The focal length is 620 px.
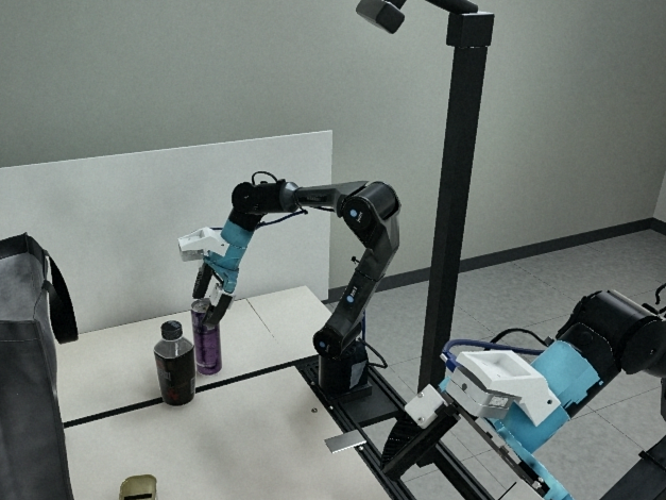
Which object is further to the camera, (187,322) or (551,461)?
(551,461)

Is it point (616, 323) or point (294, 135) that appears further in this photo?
point (294, 135)

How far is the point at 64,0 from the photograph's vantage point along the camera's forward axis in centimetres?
216.0

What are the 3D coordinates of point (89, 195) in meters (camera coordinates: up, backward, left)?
(0.115, -1.299, 0.515)

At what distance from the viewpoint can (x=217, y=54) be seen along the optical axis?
97.59 inches

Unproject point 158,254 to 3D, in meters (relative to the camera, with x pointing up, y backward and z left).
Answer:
(-0.011, -1.424, 0.404)

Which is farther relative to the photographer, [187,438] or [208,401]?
[208,401]

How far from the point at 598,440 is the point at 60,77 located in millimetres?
2422

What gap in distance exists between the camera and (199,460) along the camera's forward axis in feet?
3.522

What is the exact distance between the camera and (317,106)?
9.091ft

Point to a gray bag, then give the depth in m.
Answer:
(0,383), 0.756 m

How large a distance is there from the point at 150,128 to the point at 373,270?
168.6cm

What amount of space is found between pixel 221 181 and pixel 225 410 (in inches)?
20.56

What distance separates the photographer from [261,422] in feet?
3.819

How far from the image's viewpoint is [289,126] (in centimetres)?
274.7

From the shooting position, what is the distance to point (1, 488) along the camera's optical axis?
2.629ft

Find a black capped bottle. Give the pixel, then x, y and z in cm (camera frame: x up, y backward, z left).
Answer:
[178,381], at (-24.8, -116.5, 29.2)

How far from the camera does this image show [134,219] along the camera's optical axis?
1364mm

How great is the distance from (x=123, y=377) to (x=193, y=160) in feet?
1.605
